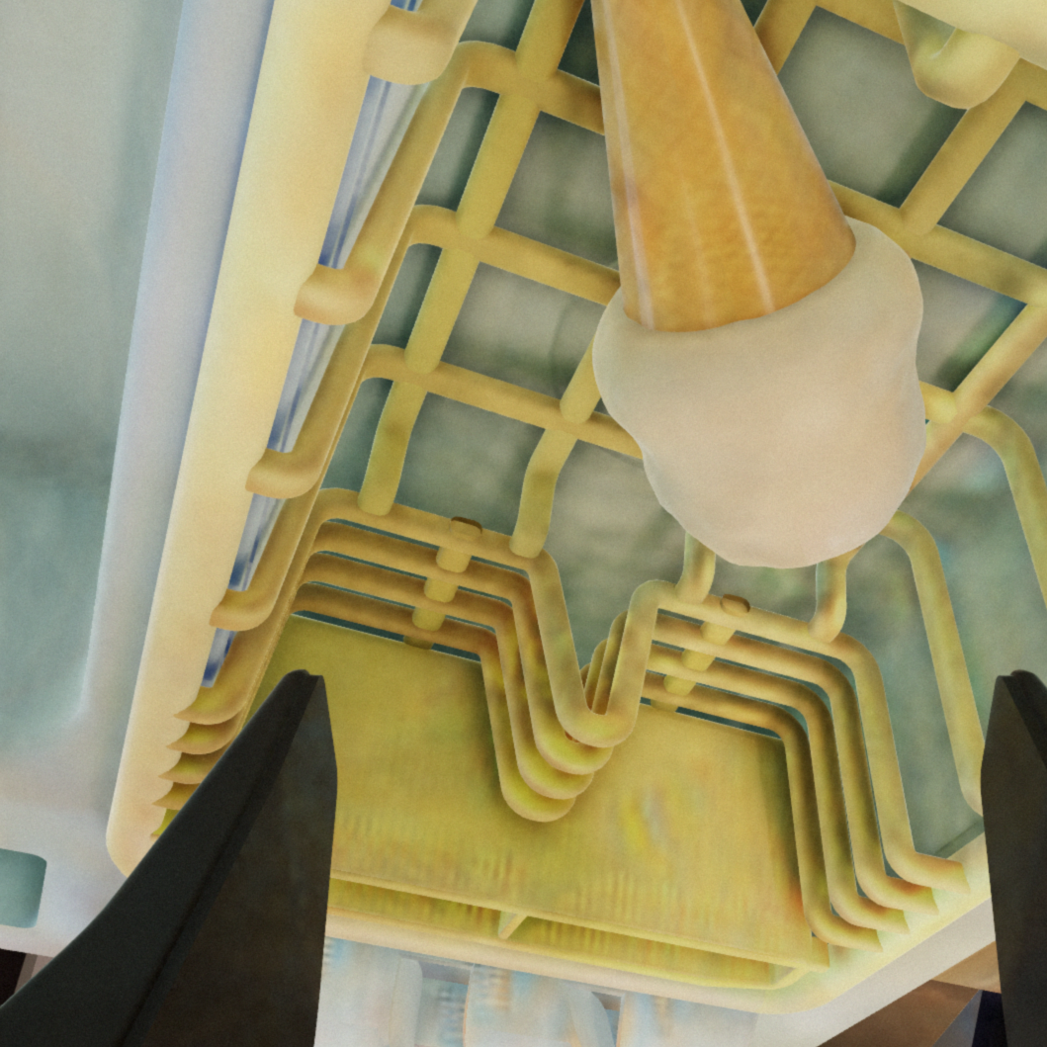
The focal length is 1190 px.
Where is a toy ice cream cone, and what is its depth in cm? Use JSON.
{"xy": [802, 435], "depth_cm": 13.7}
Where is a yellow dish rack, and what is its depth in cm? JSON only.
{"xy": [459, 755], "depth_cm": 20.4}
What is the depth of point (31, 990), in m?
0.067
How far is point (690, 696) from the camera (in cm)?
22.1
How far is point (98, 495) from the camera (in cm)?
20.5
